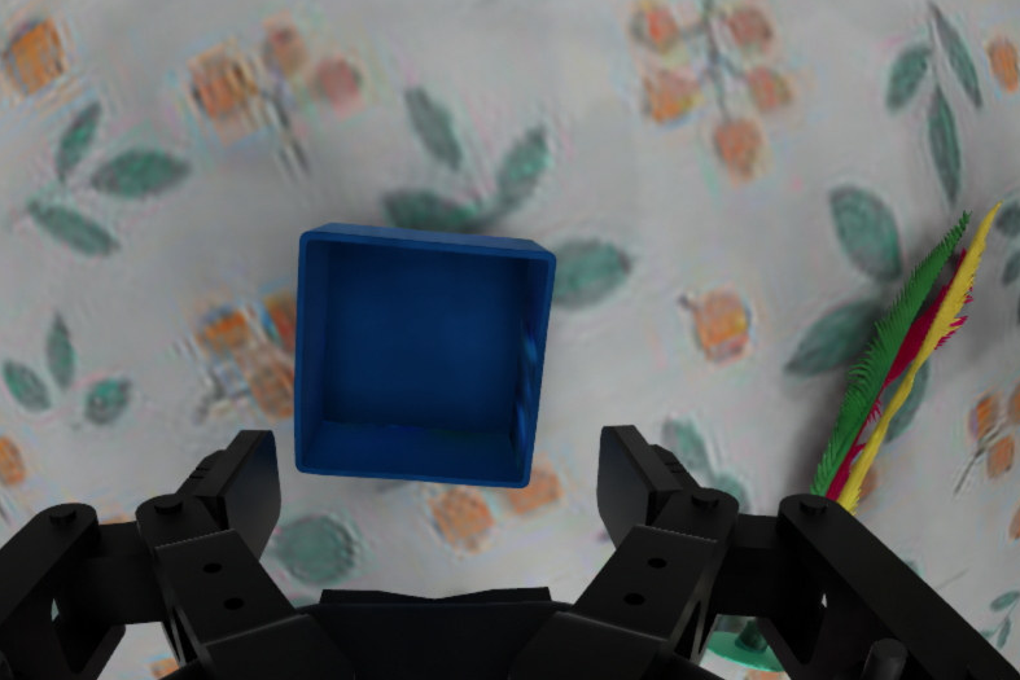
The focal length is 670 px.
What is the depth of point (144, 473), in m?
0.224
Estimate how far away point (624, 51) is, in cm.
19.9
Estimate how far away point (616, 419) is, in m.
0.226
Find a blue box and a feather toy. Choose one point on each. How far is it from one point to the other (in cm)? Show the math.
Blue box: pixel (402, 398), depth ≈ 20.0 cm
Feather toy: pixel (858, 407), depth ≈ 20.7 cm
Offset across the image ≈ 15.7 cm
Depth offset = 20.7 - 20.0 = 0.7 cm
Distance = sqrt(offset across the image^2 + depth offset^2) = sqrt(15.7^2 + 0.7^2) = 15.7 cm
